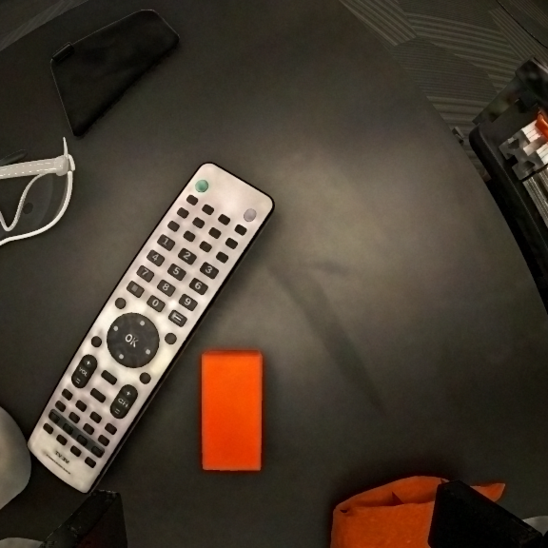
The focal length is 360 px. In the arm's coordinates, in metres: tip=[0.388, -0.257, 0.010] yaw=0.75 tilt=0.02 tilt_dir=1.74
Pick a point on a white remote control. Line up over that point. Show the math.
White remote control: pixel (142, 349)
Spot straight below the gripper: (261, 418)
Gap right in the image ≈ -0.062 m
Gap up in the image ≈ 0.042 m
Image right, in the arm's axes = (cos(yaw), sin(yaw)) = (cos(0.75), sin(0.75)) = (0.732, 0.682)
Image up, in the arm's axes = (-sin(yaw), cos(yaw)) = (-0.682, 0.732)
Move = gap right × image right + gap up × image up = -0.062 × (0.732, 0.682) + 0.042 × (-0.682, 0.732) = (-0.074, -0.012) m
Goal = tip + move = (0.388, -0.257) + (-0.074, -0.012) = (0.314, -0.269) m
Distance to move = √((-0.074)² + (-0.012)²) = 0.075 m
Lined up already (within 0.02 m)? 0.075 ≥ 0.02, so no
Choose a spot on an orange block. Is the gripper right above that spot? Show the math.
Orange block: pixel (223, 438)
Spot straight below the gripper: (261, 418)
Gap right in the image ≈ -0.020 m
Gap up in the image ≈ -0.001 m
Image right, in the arm's axes = (cos(yaw), sin(yaw)) = (cos(0.75), sin(0.75)) = (0.732, 0.682)
Image up, in the arm's axes = (-sin(yaw), cos(yaw)) = (-0.682, 0.732)
Move = gap right × image right + gap up × image up = -0.020 × (0.732, 0.682) + (-0.001) × (-0.682, 0.732) = (-0.014, -0.014) m
Goal = tip + move = (0.388, -0.257) + (-0.014, -0.014) = (0.374, -0.271) m
Distance to move = √((-0.014)² + (-0.014)²) = 0.01980 m
Lined up (within 0.02 m)? 0.01980 < 0.02, so yes
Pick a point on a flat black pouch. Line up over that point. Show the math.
Flat black pouch: pixel (99, 63)
Spot straight below the gripper: (261, 418)
Gap right in the image ≈ -0.114 m
Gap up in the image ≈ 0.235 m
Image right, in the arm's axes = (cos(yaw), sin(yaw)) = (cos(0.75), sin(0.75)) = (0.732, 0.682)
Image up, in the arm's axes = (-sin(yaw), cos(yaw)) = (-0.682, 0.732)
Move = gap right × image right + gap up × image up = -0.114 × (0.732, 0.682) + 0.235 × (-0.682, 0.732) = (-0.244, 0.094) m
Goal = tip + move = (0.388, -0.257) + (-0.244, 0.094) = (0.144, -0.163) m
Distance to move = √((-0.244)² + 0.094²) = 0.261 m
Lined up already (within 0.02 m)? 0.261 ≥ 0.02, so no
